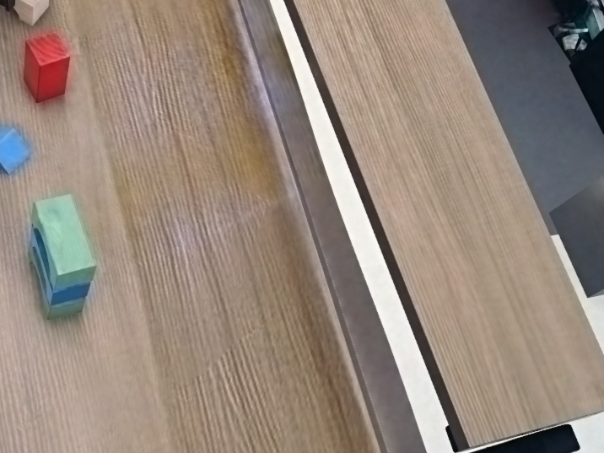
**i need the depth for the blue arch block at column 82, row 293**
605 millimetres

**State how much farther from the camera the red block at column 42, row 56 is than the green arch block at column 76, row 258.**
95 millimetres

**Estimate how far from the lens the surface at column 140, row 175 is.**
711 millimetres

